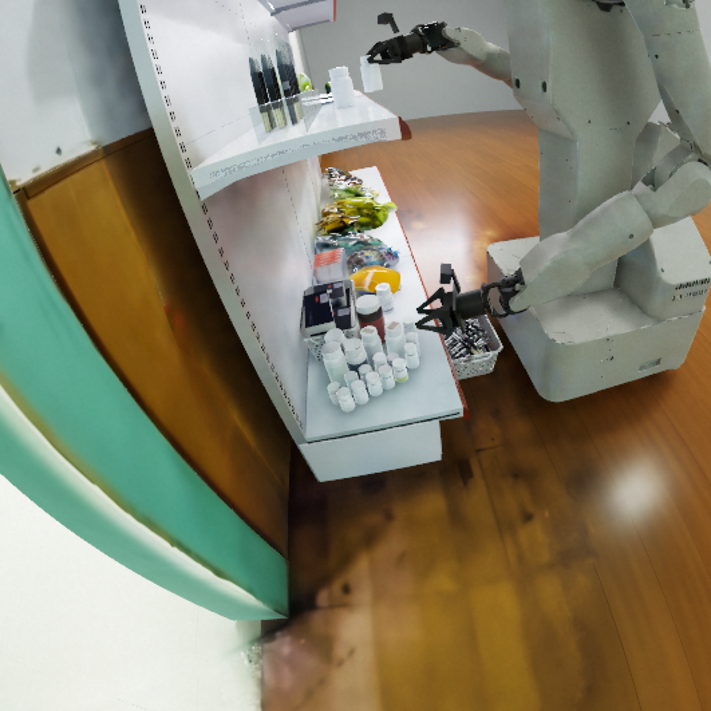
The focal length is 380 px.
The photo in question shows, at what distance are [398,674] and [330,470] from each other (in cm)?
48.3

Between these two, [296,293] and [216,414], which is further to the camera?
[296,293]

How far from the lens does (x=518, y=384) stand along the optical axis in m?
0.99

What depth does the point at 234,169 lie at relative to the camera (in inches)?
17.66

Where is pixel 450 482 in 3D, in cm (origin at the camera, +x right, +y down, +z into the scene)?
(21.5, 29.3, 82.6)

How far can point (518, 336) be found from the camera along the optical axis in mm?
939

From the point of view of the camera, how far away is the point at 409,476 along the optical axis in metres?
0.87

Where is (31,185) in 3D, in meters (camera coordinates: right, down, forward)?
(-0.329, -0.165, 0.261)

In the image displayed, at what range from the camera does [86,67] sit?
12.79 inches

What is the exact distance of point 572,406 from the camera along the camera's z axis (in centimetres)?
88.7

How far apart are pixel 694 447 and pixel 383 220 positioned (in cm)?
137.4

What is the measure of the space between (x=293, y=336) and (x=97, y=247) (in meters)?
0.54

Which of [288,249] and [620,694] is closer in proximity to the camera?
[620,694]

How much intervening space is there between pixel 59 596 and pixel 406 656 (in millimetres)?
982

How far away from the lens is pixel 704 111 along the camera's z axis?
0.34 m

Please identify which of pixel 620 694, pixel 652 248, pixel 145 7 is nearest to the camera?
pixel 145 7

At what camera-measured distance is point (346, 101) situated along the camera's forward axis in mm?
670
